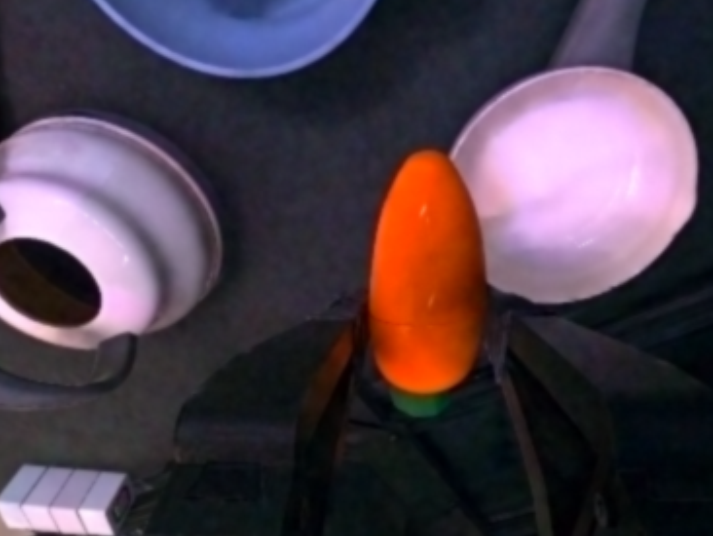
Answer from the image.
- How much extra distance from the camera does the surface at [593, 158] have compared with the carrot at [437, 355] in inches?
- about 4.0 inches
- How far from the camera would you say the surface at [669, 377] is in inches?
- about 2.9 inches
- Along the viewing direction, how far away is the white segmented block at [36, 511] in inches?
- about 15.5 inches
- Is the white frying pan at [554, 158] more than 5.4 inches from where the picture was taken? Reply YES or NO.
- YES
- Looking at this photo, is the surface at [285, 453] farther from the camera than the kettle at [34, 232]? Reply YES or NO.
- NO
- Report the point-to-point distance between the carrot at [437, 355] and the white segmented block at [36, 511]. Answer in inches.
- about 16.7 inches
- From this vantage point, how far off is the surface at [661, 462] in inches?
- about 2.7 inches
